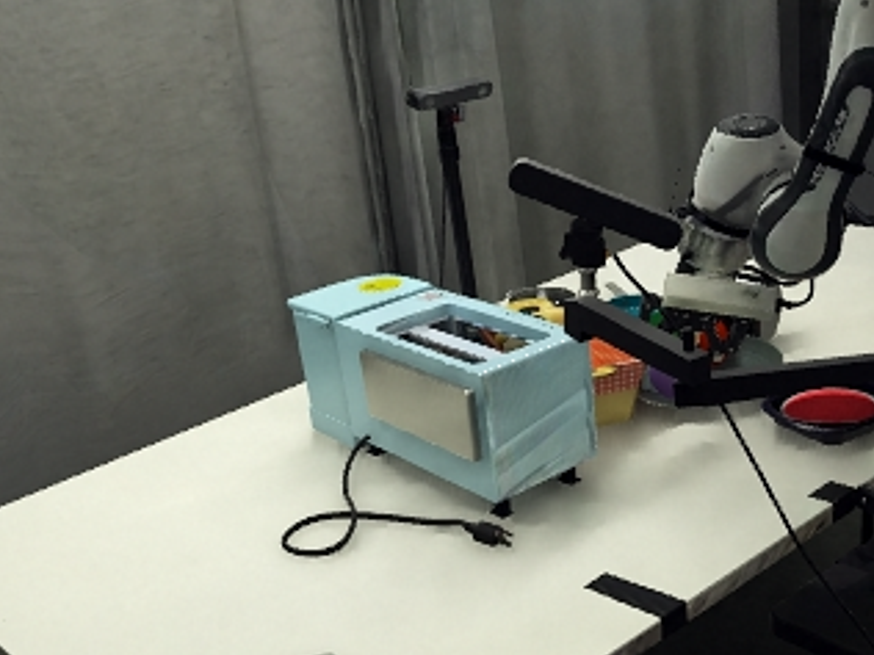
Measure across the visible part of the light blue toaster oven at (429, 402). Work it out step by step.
Real span ≈ 23.8 cm
Edges: (404, 458), (478, 301)
Span in pixels = √((478 - 404)² + (458 - 301)²) = 174 px
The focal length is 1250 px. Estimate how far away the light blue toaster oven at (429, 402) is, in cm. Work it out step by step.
Depth = focal length × real span / span in pixels = 1250 × 23.8 / 174 = 171.0 cm
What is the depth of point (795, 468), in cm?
160.5
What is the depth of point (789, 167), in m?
1.44
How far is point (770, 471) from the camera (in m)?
1.61
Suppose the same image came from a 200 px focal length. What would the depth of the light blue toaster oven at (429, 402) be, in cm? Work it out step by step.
Depth = focal length × real span / span in pixels = 200 × 23.8 / 174 = 27.4 cm
